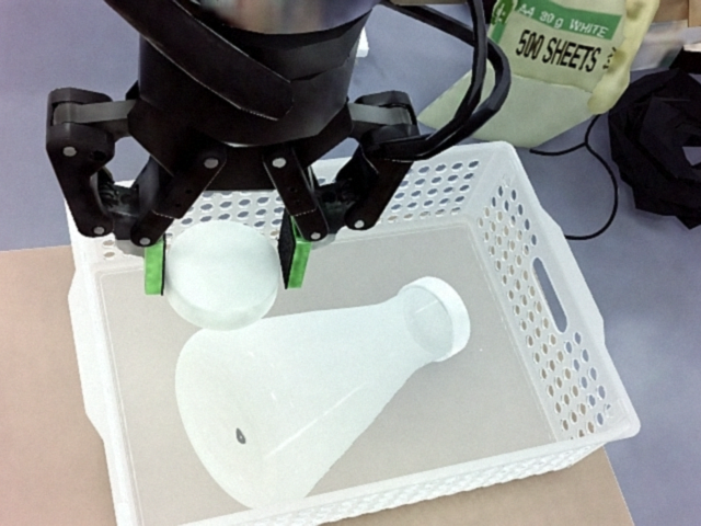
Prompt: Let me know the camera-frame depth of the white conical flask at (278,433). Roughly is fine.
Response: Around 0.5 m.

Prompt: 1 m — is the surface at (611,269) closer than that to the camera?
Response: no

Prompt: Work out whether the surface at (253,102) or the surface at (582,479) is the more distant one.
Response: The surface at (582,479) is more distant.

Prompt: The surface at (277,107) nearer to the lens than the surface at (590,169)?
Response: yes

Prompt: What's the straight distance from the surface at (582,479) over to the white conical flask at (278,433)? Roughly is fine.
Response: I'd say 0.2 m.

